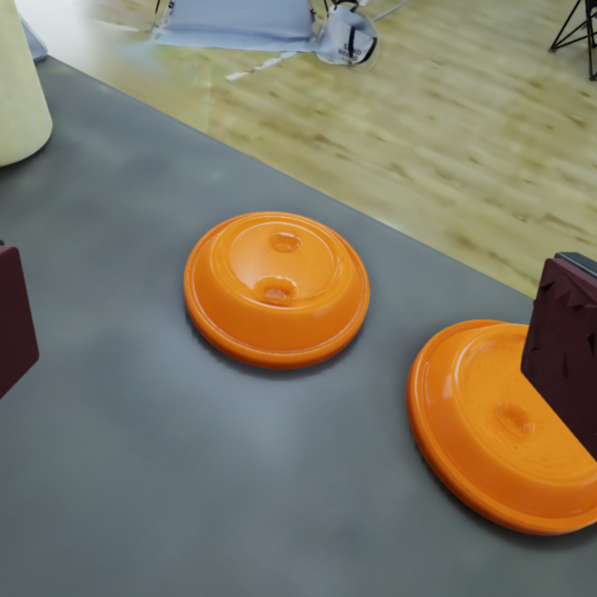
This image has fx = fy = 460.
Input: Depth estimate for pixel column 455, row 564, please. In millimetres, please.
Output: About 168 millimetres.
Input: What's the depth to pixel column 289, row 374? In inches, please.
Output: Its depth is about 7.9 inches.
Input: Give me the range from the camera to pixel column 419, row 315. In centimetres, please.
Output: Pixel column 419, row 315 sits about 23.0 centimetres away.
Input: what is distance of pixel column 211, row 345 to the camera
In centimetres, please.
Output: Maybe 20.4 centimetres.
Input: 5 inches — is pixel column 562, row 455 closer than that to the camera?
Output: no
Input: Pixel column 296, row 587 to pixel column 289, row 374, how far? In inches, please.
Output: 3.0 inches
